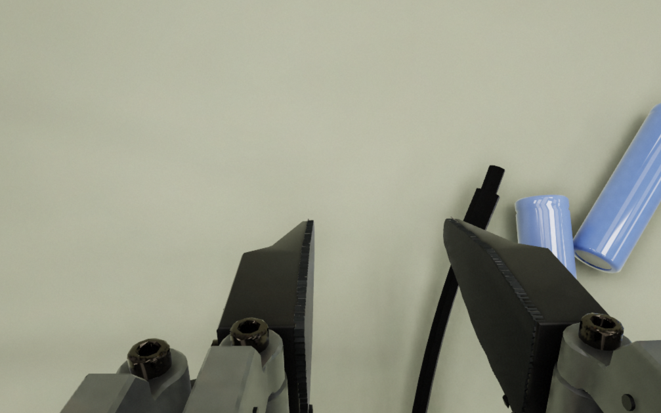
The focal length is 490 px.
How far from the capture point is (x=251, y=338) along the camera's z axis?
66 mm

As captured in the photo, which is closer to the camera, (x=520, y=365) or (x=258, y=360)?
(x=258, y=360)

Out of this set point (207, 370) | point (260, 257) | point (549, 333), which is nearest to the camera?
point (207, 370)

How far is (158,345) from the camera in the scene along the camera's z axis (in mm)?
65

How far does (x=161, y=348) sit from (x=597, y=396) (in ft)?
0.189

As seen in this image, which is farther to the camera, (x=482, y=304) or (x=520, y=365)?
(x=482, y=304)

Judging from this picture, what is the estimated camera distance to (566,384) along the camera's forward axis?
70mm

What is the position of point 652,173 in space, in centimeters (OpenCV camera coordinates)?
(11.2, -1.2, 16.9)

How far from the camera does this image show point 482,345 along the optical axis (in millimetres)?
101

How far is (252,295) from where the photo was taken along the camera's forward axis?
8.3 centimetres

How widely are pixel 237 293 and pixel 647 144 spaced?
0.530 feet

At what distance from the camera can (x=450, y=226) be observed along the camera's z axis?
126 mm

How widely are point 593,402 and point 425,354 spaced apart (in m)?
0.102

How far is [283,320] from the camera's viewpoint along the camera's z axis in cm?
7.6

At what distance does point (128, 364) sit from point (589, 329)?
61mm

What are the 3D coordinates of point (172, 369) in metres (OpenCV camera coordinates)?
(-0.021, 0.021, 0.064)

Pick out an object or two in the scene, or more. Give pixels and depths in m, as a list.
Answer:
- light blue battery [629,210]: 0.167 m
- black cable [444,302]: 0.165 m

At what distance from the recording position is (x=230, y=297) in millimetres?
83
